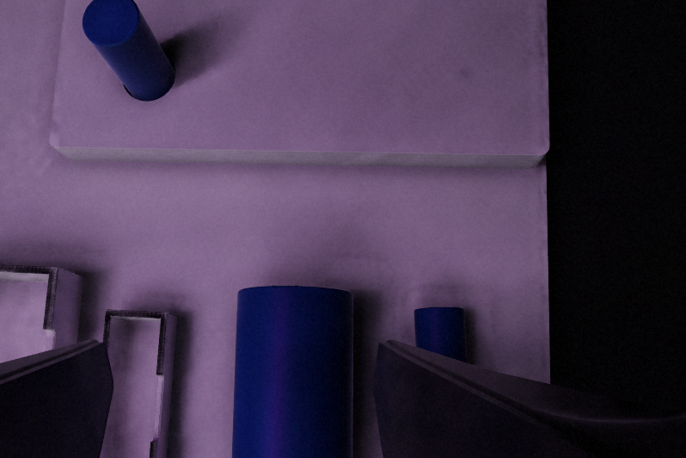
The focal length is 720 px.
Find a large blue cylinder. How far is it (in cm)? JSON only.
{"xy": [290, 443], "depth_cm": 17.9}
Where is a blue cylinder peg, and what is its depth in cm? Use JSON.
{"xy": [127, 41], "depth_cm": 18.8}
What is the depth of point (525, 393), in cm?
6.6
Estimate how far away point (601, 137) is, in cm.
22.4
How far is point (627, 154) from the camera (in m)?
0.222
